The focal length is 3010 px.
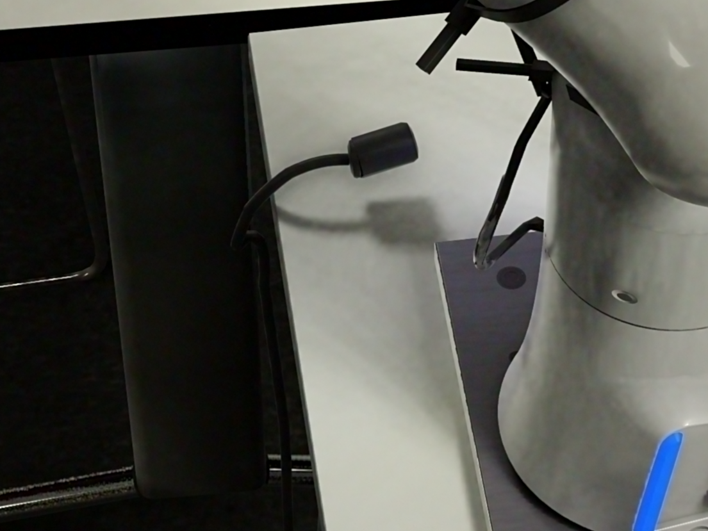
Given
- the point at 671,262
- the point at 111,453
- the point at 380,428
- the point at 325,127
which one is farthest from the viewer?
the point at 111,453

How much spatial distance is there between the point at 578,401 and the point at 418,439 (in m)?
0.126

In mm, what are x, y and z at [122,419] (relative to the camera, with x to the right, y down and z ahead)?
(-184, 123, 2398)

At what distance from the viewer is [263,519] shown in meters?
2.336

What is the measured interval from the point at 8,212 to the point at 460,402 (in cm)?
111.6

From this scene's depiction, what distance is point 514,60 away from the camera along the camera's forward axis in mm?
1621

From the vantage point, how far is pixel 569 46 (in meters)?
1.115

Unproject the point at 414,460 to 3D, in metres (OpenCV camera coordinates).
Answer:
(0.029, 0.095, 1.456)

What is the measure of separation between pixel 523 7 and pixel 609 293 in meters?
0.216

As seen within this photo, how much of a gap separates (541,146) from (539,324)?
231 millimetres

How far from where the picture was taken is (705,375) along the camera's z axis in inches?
52.27

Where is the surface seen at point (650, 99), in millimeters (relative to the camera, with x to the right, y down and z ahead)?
(108, -61, 1098)

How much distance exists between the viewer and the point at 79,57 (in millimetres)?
2645

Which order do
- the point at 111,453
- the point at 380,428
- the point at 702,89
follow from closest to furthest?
the point at 702,89, the point at 380,428, the point at 111,453

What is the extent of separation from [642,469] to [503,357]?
0.141 m

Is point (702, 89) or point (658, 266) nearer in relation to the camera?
point (702, 89)

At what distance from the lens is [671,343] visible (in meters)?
1.308

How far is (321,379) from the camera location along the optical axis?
58.55 inches

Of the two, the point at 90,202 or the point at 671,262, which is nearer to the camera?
the point at 671,262

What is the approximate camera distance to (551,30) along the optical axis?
111.5cm

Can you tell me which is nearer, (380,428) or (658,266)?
(658,266)

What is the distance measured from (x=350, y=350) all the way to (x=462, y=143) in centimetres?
14.9

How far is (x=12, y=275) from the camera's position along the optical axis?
249.1 centimetres
